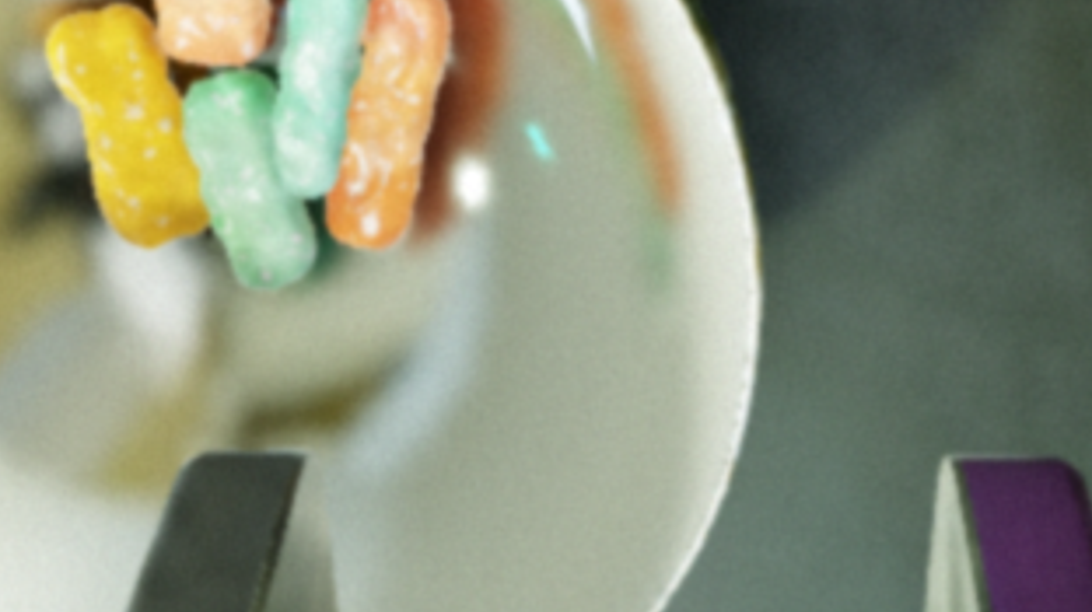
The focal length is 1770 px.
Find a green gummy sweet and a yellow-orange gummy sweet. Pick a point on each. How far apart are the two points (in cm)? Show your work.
Green gummy sweet: at (309, 124), depth ≈ 21.1 cm
Yellow-orange gummy sweet: at (138, 141), depth ≈ 21.2 cm
Gap across the image ≈ 2.1 cm
Depth gap = 21.2 - 21.1 = 0.1 cm
Total distance = sqrt(gap across the image^2 + depth gap^2) = sqrt(2.1^2 + 0.1^2) = 2.1 cm
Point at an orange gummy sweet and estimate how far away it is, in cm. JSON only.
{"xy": [379, 201], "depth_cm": 21.2}
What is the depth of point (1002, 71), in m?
0.212
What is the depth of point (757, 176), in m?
0.218
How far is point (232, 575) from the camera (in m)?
0.080
